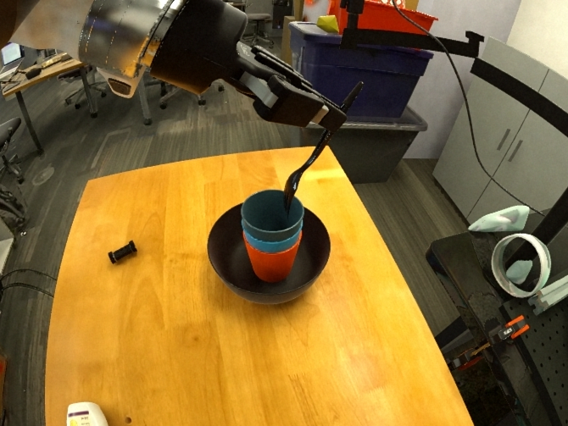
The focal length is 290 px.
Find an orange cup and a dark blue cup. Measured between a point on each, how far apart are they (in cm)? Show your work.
Orange cup: pixel (260, 263), depth ≈ 37.1 cm
Dark blue cup: pixel (264, 205), depth ≈ 37.8 cm
Gap across the image ≈ 7.8 cm
Depth gap = 37.8 − 37.1 = 0.7 cm
Total distance = √(gap across the image² + depth gap²) = √(7.8² + 0.7²) = 7.8 cm
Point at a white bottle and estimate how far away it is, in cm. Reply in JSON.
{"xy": [84, 418], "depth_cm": 21.6}
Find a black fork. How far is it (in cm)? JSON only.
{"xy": [321, 144], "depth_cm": 28.0}
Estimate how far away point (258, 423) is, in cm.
29.4
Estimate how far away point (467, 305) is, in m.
0.373
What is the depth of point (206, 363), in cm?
33.1
